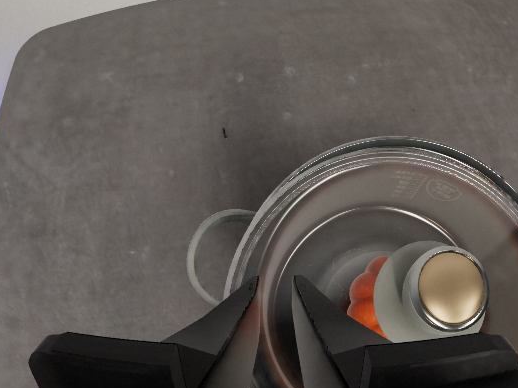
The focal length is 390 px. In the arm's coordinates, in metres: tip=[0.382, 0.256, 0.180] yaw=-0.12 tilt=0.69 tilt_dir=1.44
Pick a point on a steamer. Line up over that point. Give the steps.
Steamer: at (194, 243)
Spot straight below the gripper: (278, 312)
Offset right in the image ≈ -0.056 m
Offset up in the image ≈ 0.049 m
Image right, in the arm's axes = (cos(yaw), sin(yaw)) = (cos(-0.12), sin(-0.12)) = (0.993, -0.120)
Image up, in the arm's axes = (-sin(yaw), cos(yaw)) = (0.120, 0.993)
Move = offset right * image right + offset up * image up = -0.056 * (0.993, -0.120) + 0.049 * (0.120, 0.993) = (-0.050, 0.055) m
New position = tip + move = (0.382, 0.256) + (-0.050, 0.055) = (0.332, 0.311) m
Length of the move = sqrt((-0.050)^2 + 0.055^2) = 0.074 m
Lined up already (within 0.02 m)? 0.074 >= 0.02, so no
